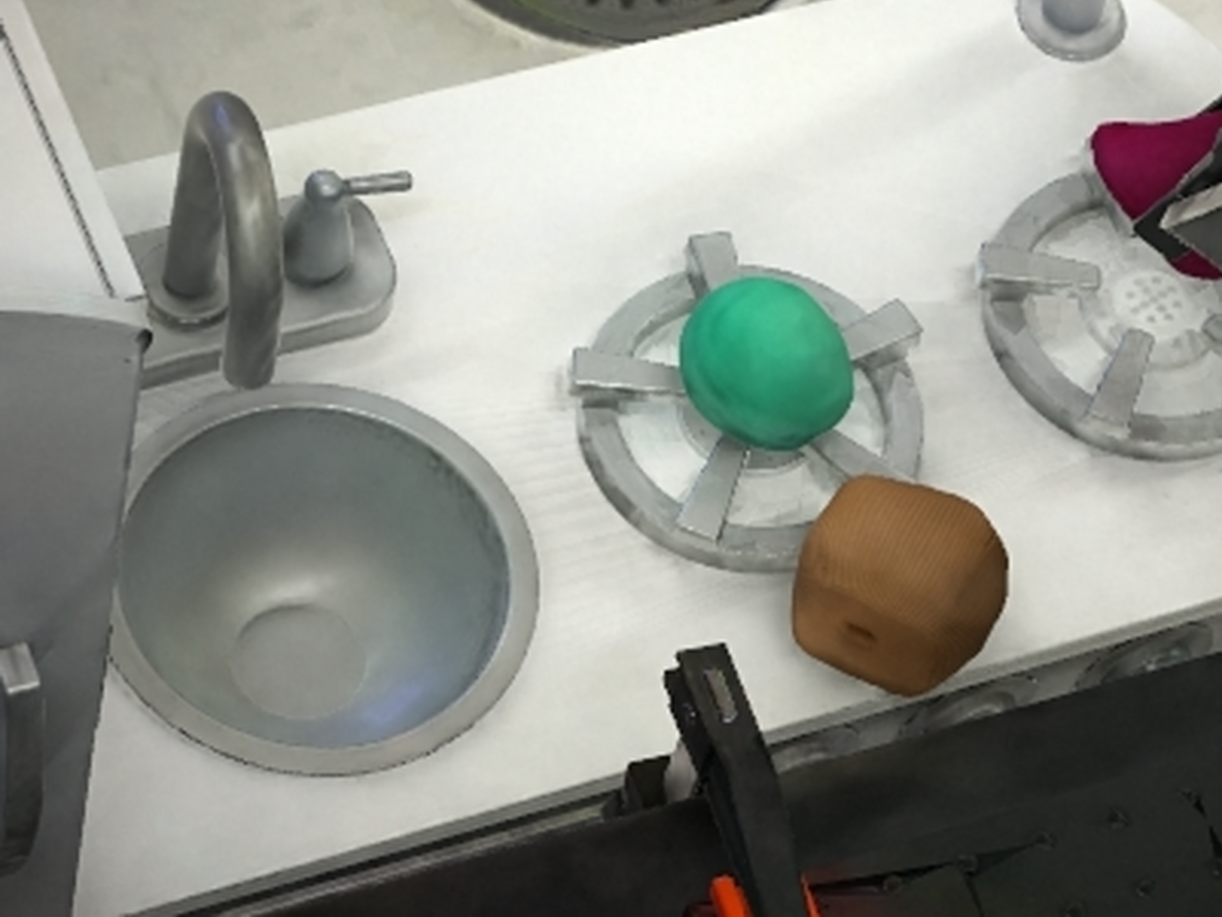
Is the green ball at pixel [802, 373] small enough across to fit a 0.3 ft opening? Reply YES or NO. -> YES
